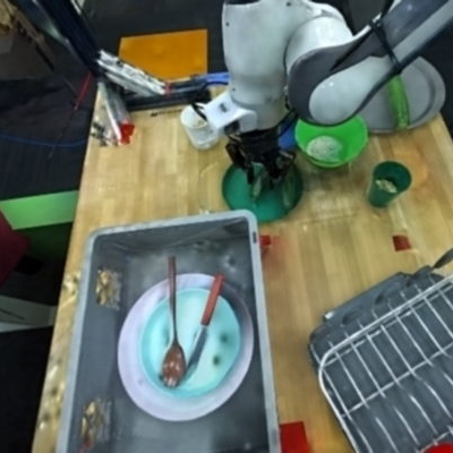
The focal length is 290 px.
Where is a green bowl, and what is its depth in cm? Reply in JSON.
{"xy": [358, 138], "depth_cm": 66.9}
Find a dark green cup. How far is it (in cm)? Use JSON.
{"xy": [399, 172], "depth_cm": 60.5}
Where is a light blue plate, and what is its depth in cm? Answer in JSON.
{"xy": [187, 300], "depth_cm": 56.7}
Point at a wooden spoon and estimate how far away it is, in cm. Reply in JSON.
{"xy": [173, 373], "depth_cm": 51.1}
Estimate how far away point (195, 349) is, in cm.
52.1
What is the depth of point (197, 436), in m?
0.48
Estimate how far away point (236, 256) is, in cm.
60.7
